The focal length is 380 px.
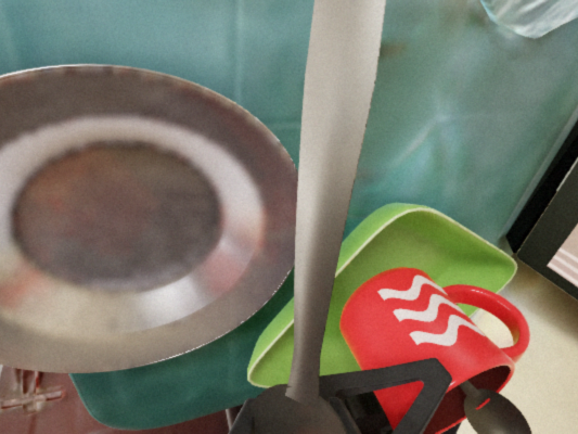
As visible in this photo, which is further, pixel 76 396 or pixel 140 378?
pixel 76 396

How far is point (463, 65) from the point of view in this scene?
0.243 meters

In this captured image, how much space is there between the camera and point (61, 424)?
707mm

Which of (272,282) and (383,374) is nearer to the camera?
(383,374)

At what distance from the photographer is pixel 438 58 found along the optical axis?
0.233 m

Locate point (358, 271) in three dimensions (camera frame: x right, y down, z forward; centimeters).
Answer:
(6.2, 4.9, 33.7)

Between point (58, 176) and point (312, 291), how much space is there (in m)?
0.171

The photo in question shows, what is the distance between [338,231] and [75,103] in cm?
13.3

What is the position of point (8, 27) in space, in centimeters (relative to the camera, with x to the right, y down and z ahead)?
(-11.4, -7.7, 15.5)

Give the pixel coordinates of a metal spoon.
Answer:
(326, 167)

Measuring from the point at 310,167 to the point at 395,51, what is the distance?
0.172 m

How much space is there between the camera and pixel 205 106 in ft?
0.567

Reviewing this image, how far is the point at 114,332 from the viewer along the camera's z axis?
255 mm

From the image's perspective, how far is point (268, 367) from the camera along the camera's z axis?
341 millimetres

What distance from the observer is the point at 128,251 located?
0.794 feet

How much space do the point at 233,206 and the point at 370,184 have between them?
105 mm

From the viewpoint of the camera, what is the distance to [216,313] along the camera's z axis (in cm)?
27.2

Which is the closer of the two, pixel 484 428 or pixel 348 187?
pixel 348 187

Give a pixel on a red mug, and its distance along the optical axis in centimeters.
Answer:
(408, 309), 24.6 centimeters
